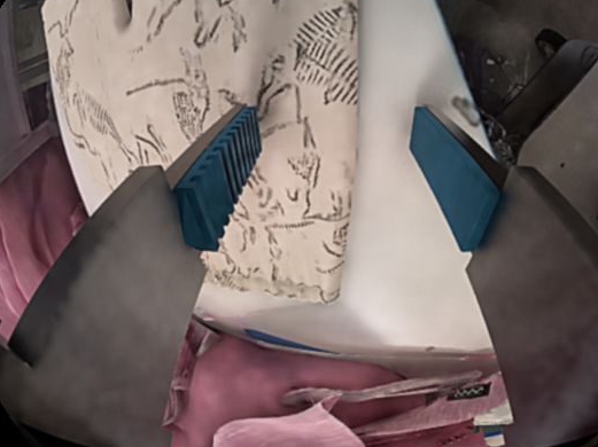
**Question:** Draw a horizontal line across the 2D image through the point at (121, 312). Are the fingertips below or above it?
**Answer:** Above

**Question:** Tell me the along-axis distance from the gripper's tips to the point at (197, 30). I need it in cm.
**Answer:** 1.4 centimetres

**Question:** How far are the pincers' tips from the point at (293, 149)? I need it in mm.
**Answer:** 21 millimetres

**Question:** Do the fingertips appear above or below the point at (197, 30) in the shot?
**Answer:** Below

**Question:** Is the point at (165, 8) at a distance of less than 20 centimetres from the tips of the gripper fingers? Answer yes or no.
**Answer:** Yes

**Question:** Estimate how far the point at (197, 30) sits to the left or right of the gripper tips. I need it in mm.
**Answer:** Left 49 millimetres

